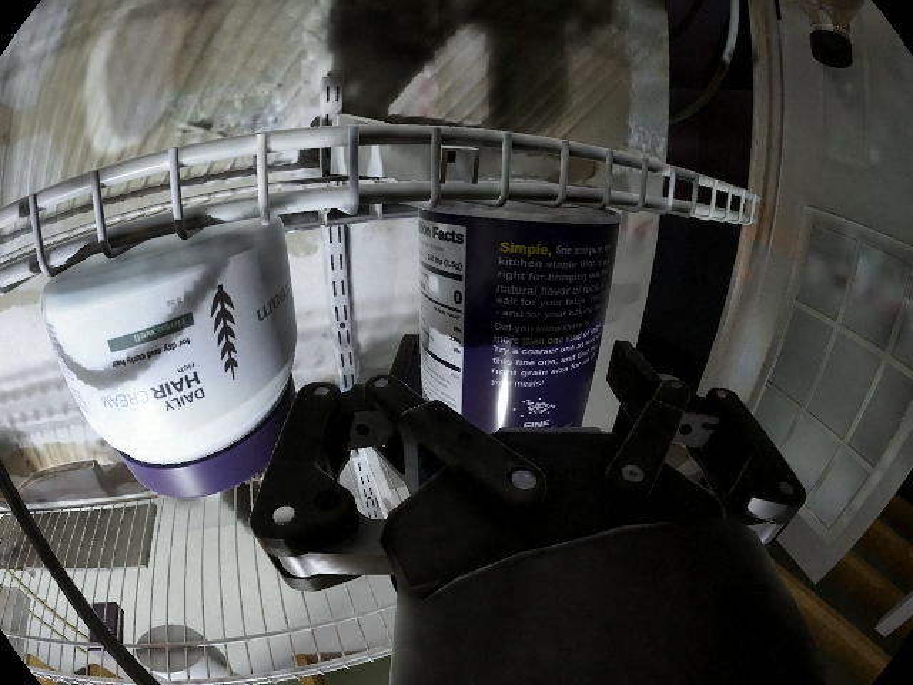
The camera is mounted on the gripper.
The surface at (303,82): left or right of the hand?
left
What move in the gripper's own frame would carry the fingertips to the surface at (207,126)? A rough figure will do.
left by 29cm, then up by 16cm, then forward by 20cm
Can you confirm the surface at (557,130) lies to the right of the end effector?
yes
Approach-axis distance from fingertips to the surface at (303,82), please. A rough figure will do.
approximately 24cm
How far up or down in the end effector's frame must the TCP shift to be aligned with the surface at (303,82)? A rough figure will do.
up by 20cm
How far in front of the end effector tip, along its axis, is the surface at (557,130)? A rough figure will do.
approximately 39cm
